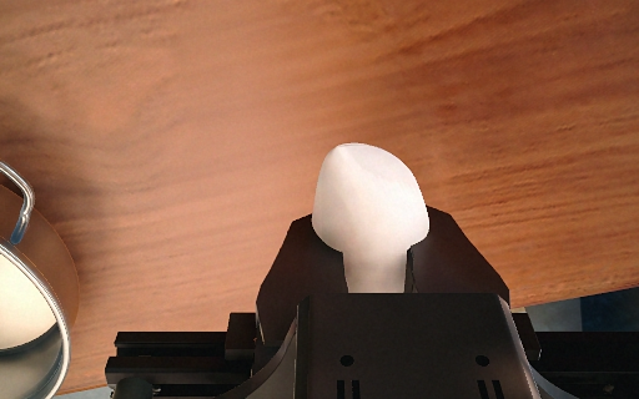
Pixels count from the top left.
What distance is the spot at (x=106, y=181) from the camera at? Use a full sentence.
The camera sees the spot at (x=106, y=181) at a depth of 8.6 inches.
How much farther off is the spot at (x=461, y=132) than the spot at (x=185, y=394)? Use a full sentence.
The distance from the camera to the spot at (x=461, y=132) minus the distance to the spot at (x=185, y=394) comes out to 3.3 inches.
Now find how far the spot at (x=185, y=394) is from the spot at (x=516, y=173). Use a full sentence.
A straight line from the spot at (x=516, y=173) to the spot at (x=185, y=394) would be 5.3 inches long.
